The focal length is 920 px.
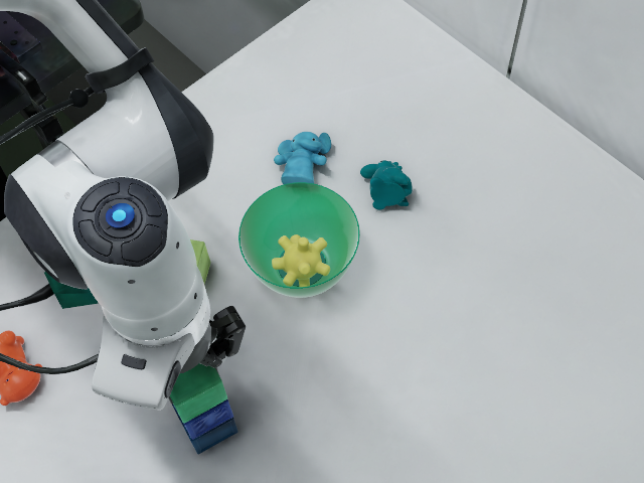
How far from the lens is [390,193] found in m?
1.211

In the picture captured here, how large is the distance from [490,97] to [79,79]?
132.0 cm

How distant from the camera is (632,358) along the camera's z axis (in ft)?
3.687

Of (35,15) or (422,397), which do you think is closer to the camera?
(35,15)

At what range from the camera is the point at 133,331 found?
75.1 centimetres

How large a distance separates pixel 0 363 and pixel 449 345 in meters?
0.547

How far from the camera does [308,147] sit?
1.249 m

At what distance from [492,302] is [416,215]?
6.24 inches

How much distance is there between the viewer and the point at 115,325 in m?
0.757

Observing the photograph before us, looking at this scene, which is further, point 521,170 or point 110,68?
point 521,170

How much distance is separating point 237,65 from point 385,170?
31.1 centimetres

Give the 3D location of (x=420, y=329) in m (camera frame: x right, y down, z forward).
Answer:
(0.123, 0.111, 1.150)

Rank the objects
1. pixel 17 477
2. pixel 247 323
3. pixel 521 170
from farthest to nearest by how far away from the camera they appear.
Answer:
pixel 521 170
pixel 247 323
pixel 17 477

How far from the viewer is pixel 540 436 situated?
1079mm

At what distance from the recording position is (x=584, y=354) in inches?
44.41

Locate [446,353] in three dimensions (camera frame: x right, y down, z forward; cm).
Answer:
(15.4, 13.9, 113.3)

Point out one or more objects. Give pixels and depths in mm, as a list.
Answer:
- blue toy (295,153): 1257 mm
- dark teal toy (381,175): 1208 mm
- dark blue block (219,430): 1054 mm
- yellow spiky toy (308,258): 1138 mm

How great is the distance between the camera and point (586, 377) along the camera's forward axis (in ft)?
3.652
